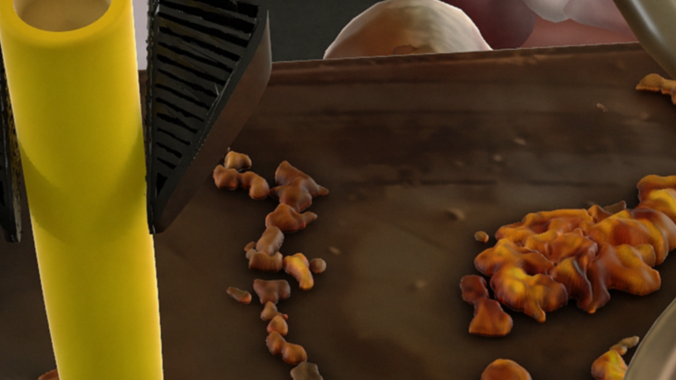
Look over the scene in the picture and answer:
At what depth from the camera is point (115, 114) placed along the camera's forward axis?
0.59m

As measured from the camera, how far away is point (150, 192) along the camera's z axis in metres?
0.60

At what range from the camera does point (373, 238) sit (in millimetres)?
964

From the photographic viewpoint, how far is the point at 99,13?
1.937 feet

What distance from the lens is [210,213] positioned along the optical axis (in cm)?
97.1

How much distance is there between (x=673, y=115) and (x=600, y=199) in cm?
6.2

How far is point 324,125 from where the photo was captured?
40.02 inches

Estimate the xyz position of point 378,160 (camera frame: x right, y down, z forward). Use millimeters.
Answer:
(15, -11, 1001)

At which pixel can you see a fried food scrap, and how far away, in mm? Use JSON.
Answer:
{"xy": [608, 266], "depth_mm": 943}

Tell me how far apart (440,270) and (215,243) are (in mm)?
78

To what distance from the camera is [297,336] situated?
3.014ft

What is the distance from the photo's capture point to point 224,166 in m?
0.99

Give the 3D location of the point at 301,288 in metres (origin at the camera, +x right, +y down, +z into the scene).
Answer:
(-0.012, 0.033, 0.938)

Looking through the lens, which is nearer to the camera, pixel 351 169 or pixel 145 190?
pixel 145 190

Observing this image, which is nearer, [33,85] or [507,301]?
[33,85]

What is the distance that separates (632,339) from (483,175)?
103 millimetres

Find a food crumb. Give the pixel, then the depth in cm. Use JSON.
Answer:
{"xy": [266, 263], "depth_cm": 94.3}

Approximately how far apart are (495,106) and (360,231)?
0.308ft

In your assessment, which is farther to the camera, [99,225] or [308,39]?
[308,39]
